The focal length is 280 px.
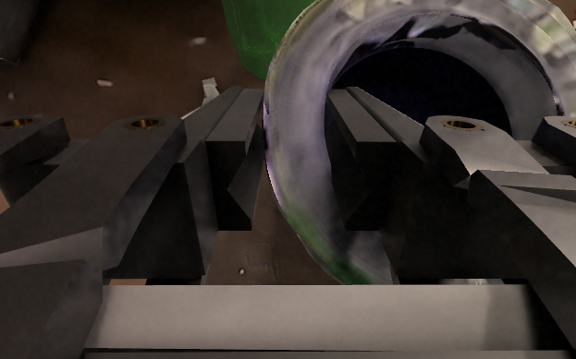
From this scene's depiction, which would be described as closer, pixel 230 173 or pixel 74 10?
pixel 230 173

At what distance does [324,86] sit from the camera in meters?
0.086

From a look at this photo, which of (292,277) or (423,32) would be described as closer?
(423,32)

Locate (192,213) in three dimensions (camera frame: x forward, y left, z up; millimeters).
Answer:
(46, 16, -6)

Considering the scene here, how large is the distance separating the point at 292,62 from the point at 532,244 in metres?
0.079

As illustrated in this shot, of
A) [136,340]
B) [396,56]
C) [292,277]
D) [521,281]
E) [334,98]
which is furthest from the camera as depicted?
[292,277]

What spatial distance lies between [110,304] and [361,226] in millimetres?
51

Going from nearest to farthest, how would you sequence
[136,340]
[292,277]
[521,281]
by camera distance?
[136,340] < [521,281] < [292,277]

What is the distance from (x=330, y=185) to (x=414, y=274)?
0.037 meters

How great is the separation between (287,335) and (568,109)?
11.8 cm

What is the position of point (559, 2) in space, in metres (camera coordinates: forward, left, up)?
(0.267, -0.264, 0.173)

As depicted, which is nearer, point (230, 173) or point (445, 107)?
point (230, 173)

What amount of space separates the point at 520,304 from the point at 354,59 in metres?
0.098

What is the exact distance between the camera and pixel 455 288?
2.1cm

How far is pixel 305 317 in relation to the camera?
2.0 centimetres

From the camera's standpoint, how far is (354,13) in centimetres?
9.0

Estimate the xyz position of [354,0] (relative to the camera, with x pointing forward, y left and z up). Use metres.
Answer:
(0.090, -0.022, 0.059)

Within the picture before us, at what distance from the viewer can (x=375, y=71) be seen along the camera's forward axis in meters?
0.151

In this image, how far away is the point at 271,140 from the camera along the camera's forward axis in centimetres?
8.1

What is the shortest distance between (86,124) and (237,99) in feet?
0.793

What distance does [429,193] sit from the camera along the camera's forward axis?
0.043m

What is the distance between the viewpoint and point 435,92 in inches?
5.84

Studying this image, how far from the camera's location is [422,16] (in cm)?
9.2
